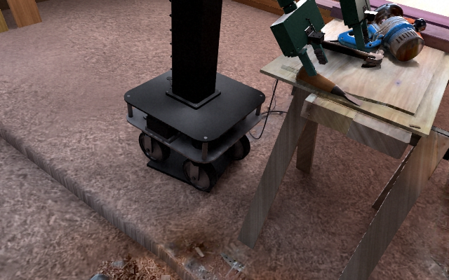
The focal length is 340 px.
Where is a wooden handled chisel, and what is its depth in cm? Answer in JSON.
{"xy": [302, 73], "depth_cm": 95.6}
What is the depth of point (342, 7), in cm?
100.0
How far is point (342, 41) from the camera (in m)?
1.20
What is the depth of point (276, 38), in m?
0.85
